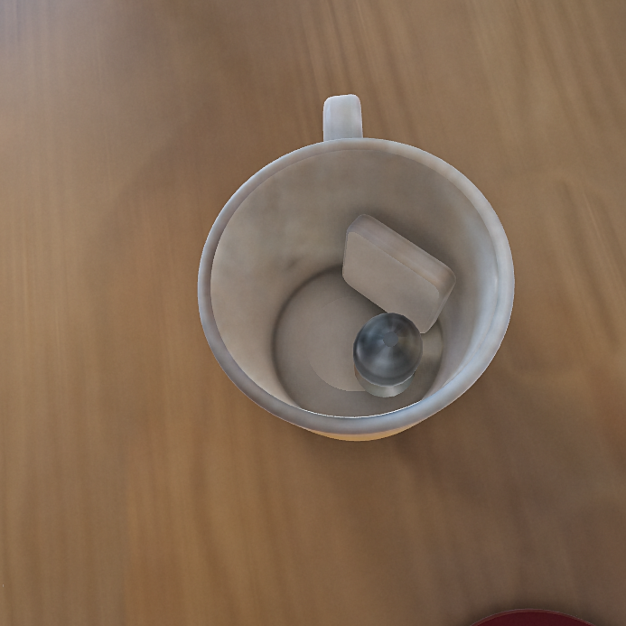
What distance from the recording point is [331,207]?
201mm

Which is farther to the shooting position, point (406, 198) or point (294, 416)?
point (406, 198)

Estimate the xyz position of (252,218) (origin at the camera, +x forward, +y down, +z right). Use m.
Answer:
(0.180, -0.030, -0.019)

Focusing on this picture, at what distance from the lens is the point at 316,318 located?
239 mm

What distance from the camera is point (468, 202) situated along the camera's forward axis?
0.164m

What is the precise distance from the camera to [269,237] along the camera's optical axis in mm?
198

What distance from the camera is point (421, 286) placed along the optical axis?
7.88 inches

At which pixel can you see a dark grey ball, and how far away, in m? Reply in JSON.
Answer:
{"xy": [389, 354], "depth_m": 0.194}

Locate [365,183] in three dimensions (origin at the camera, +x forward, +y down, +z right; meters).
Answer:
(0.188, -0.042, 0.017)

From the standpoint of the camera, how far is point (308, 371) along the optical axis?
0.232 meters

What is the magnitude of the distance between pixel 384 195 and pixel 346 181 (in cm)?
1.4

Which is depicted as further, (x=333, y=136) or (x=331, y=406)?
(x=331, y=406)

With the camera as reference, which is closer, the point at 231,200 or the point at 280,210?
the point at 231,200

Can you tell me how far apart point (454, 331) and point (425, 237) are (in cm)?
3.7

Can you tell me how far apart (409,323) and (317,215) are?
5.0 cm

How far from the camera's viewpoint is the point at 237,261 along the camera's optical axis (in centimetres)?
18.4

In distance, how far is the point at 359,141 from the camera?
171mm
